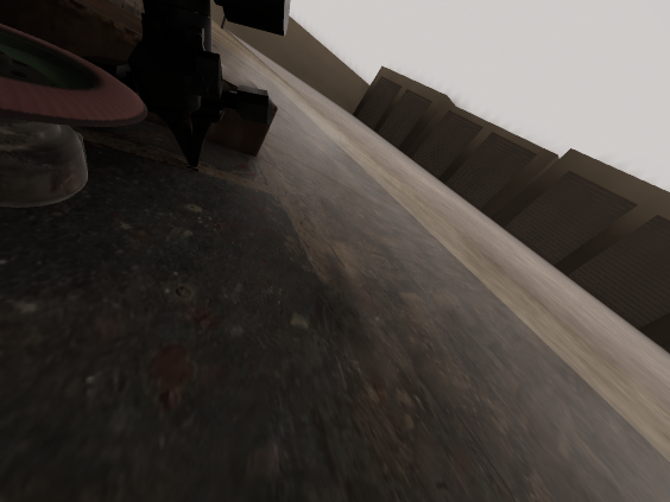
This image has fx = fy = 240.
Question: In terms of distance to the camera, which is greater: the spot at pixel x=82, y=99 or the spot at pixel x=278, y=17?
Answer: the spot at pixel x=278, y=17

Question: Tell me how far it is between the spot at pixel x=25, y=102 and the spot at pixel x=83, y=119.
Answer: around 15 millimetres

Question: please estimate depth for the spot at pixel x=80, y=62
Answer: around 112 millimetres

Question: depth from camera for the spot at pixel x=194, y=0
Answer: around 194 millimetres

Question: How far from the spot at pixel x=82, y=99 is the spot at pixel x=194, y=0?
Answer: around 195 millimetres

